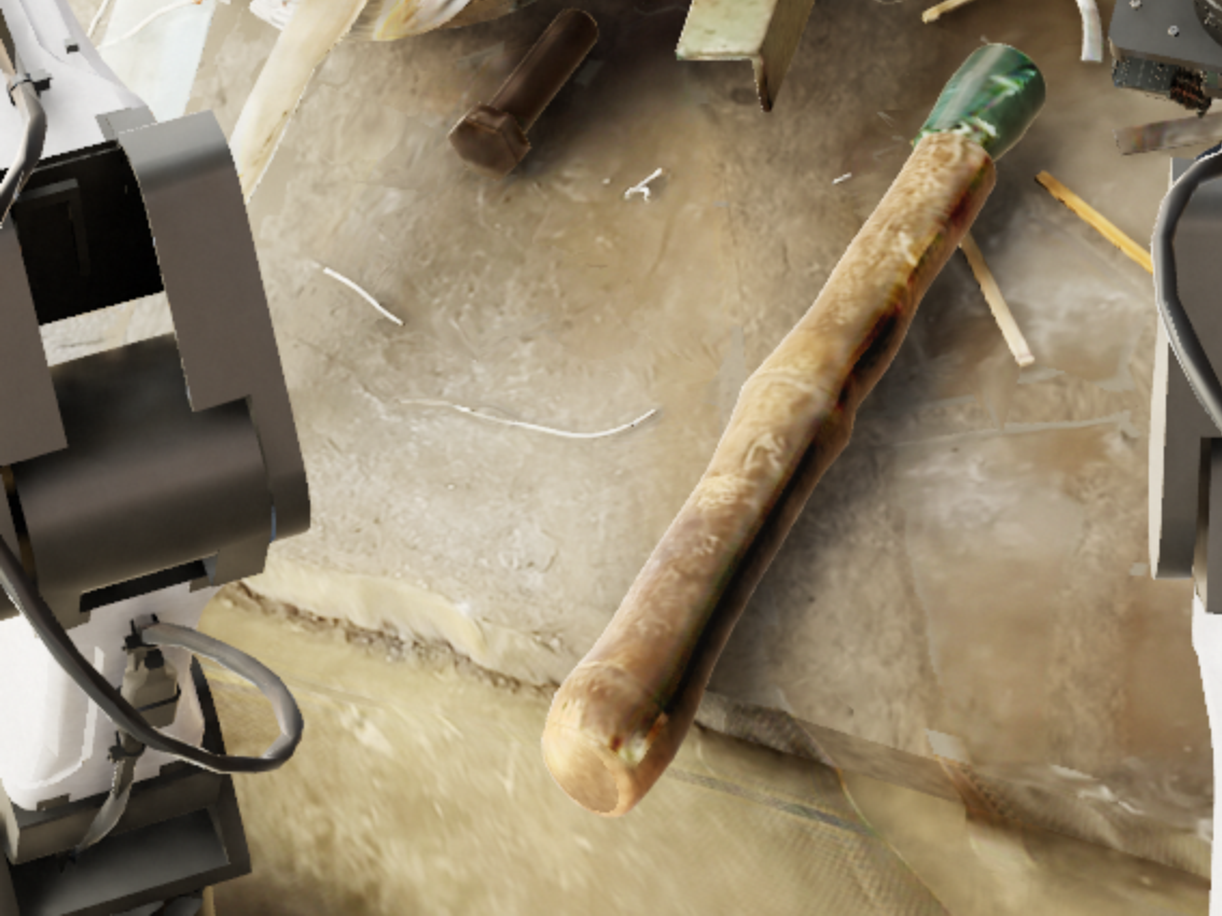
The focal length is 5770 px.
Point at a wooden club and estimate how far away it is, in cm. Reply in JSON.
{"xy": [651, 639], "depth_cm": 195.8}
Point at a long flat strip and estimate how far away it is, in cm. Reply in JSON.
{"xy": [294, 63], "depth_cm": 208.9}
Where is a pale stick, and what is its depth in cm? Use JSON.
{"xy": [1022, 350], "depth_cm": 209.2}
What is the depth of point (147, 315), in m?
2.091
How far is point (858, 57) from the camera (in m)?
2.192
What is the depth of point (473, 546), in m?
2.028
